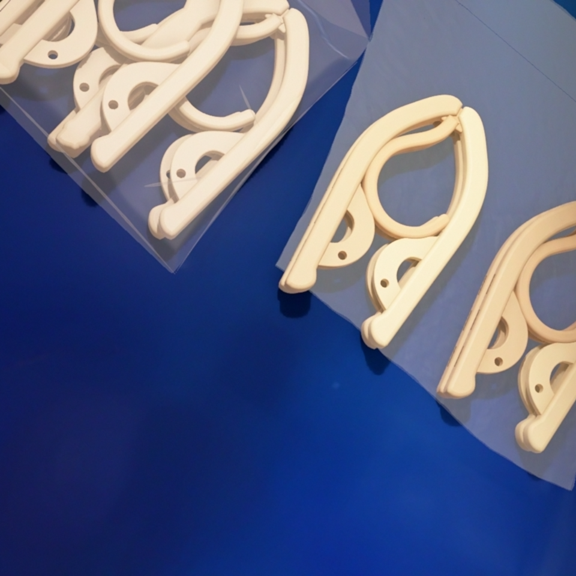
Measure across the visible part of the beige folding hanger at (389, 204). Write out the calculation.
Physical span: about 6.7 cm
Edges: (339, 172), (457, 248)
Span in pixels = sqrt((457 - 339)^2 + (248 - 172)^2) = 140 px
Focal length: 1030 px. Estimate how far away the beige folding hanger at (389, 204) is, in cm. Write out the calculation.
Distance from the camera = focal length * physical span / span in pixels = 1030 * 6.7 / 140 = 49.3 cm
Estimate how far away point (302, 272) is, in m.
0.473
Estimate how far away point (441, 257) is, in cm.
49.4
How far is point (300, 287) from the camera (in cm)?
47.2
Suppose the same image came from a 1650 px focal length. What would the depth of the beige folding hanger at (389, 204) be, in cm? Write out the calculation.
Distance from the camera = focal length * physical span / span in pixels = 1650 * 6.7 / 140 = 79.0 cm
